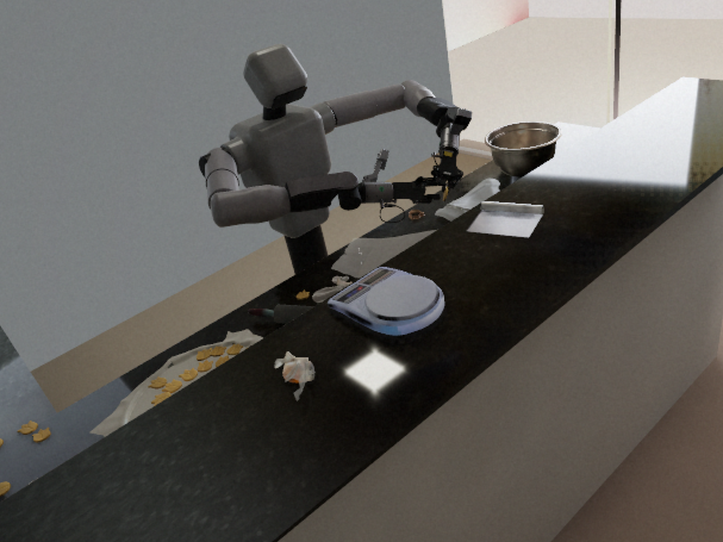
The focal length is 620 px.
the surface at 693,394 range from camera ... 2.3 meters
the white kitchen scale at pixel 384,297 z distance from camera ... 1.2 meters
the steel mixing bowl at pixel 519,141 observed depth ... 2.3 meters
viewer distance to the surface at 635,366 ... 2.0 meters
